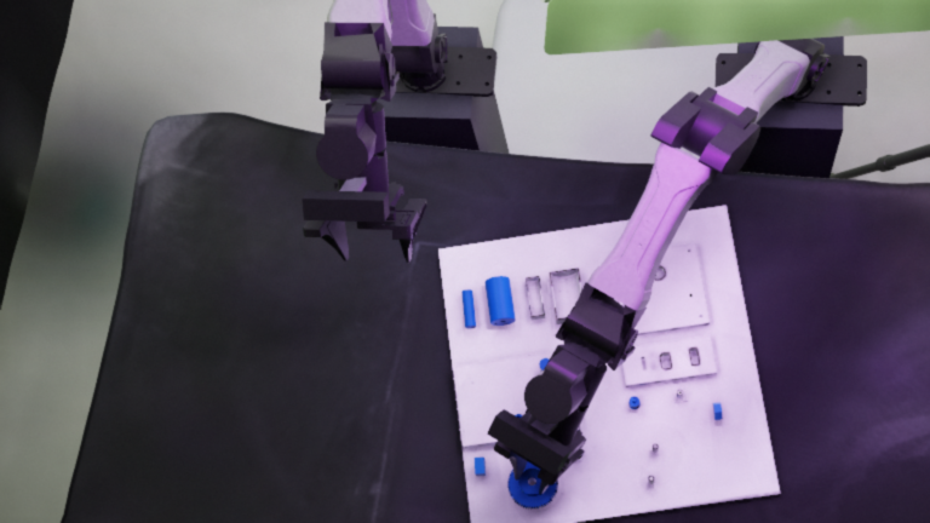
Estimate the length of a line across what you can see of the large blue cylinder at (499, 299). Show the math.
Physical size ~ 6.4 cm
Endpoints: (496, 276), (503, 325)
Apparent size = sqrt((503 - 496)**2 + (325 - 276)**2) = 49 px
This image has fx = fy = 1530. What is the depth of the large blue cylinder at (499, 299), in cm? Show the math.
Distance from the camera = focal length * physical size / apparent size = 1530 * 6.4 / 49 = 199.8 cm
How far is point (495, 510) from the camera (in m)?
1.919
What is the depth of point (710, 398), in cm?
193.0
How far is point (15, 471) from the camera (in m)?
2.789
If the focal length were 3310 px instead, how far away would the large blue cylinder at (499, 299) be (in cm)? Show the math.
Distance from the camera = focal length * physical size / apparent size = 3310 * 6.4 / 49 = 432.3 cm
